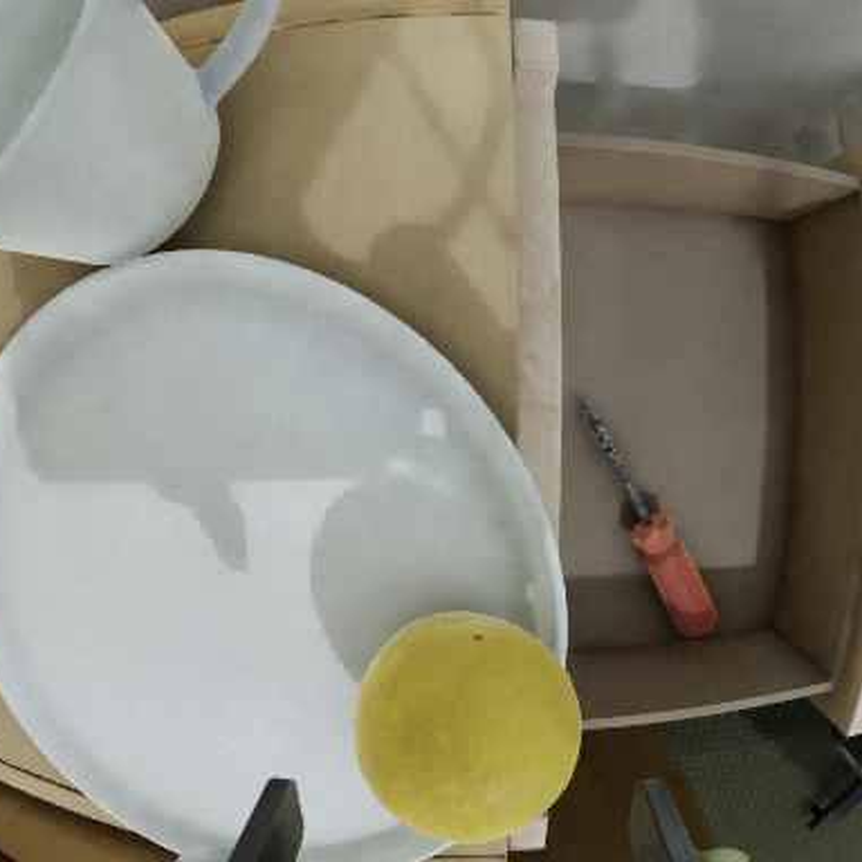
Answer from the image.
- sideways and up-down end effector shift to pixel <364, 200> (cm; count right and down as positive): [-3.4, -17.1]
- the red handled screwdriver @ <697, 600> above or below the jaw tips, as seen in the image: above
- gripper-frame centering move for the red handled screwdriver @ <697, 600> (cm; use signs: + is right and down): [15.5, 3.6]
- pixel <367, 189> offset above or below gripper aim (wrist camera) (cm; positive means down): -17.5
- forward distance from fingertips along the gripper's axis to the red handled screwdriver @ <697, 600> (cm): 20.4
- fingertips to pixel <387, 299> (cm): 15.0
